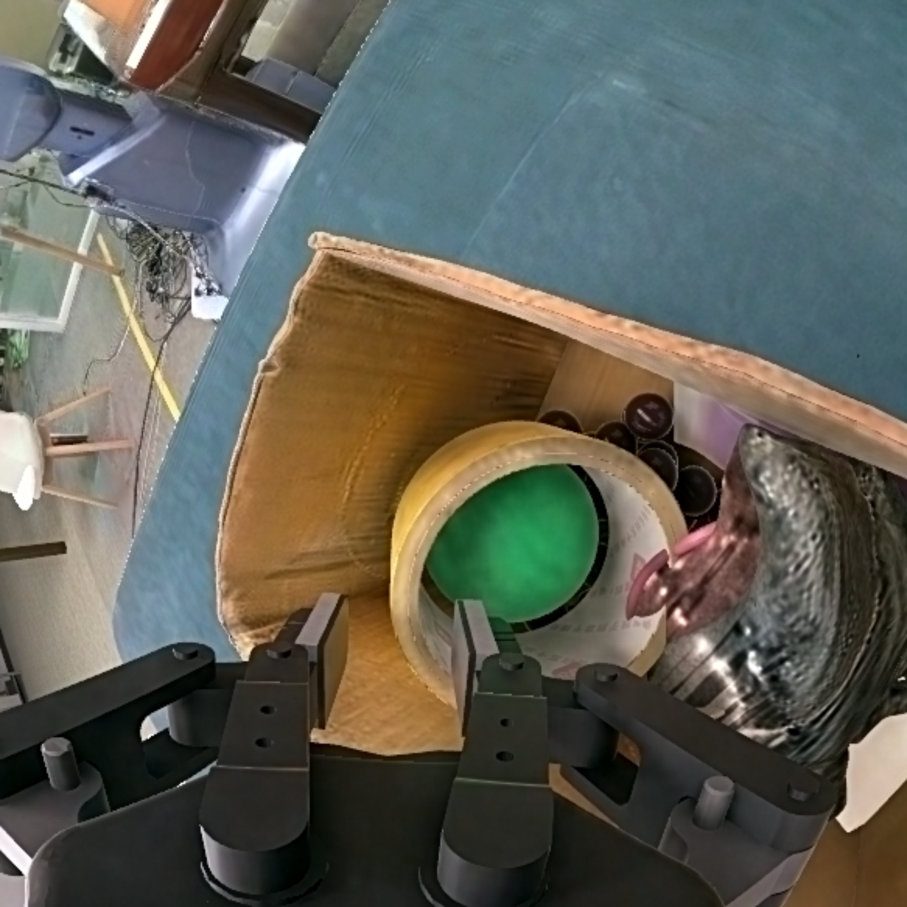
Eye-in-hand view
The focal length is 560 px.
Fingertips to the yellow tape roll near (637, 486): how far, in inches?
3.0 inches
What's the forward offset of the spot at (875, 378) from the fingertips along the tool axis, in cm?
3.2 centimetres
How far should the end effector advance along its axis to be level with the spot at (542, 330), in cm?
8.5 centimetres
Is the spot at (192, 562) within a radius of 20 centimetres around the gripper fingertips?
no
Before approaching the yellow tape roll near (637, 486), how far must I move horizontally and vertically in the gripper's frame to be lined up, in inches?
right: 2.6 inches, up: 1.6 inches
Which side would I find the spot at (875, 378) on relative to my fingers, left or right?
right
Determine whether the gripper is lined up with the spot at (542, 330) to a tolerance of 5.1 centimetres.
no
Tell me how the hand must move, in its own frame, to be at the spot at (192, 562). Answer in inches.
left: 7.8 inches, down: 3.3 inches, forward: 12.6 inches
